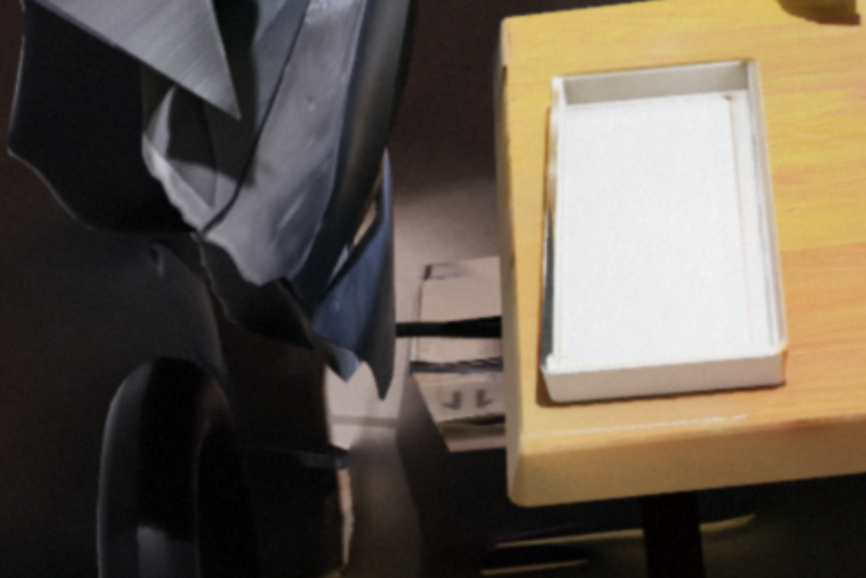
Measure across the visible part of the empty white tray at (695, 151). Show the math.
True size: about 19.0 cm
Edge pixels: (545, 238), (775, 219)
Size in pixels = sqrt((775 - 545)^2 + (238 - 219)^2) = 231 px
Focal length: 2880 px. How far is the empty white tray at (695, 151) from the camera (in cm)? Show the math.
Depth = focal length * true size / size in pixels = 2880 * 19.0 / 231 = 236.9 cm
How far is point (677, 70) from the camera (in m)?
2.611
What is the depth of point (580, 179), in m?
2.517
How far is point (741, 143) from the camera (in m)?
2.535
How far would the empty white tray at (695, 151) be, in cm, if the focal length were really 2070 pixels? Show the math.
Depth = focal length * true size / size in pixels = 2070 * 19.0 / 231 = 170.3 cm
